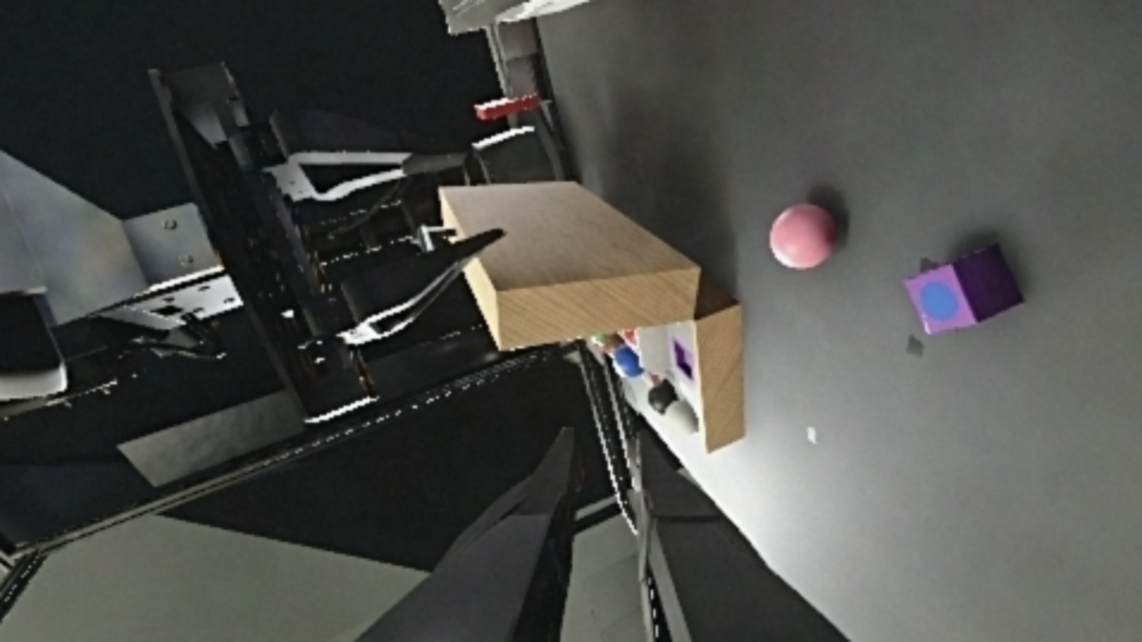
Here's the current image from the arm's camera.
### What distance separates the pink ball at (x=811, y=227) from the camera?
23.6 cm

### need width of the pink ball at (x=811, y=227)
2.9 cm

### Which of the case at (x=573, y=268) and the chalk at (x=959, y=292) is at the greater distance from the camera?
The case

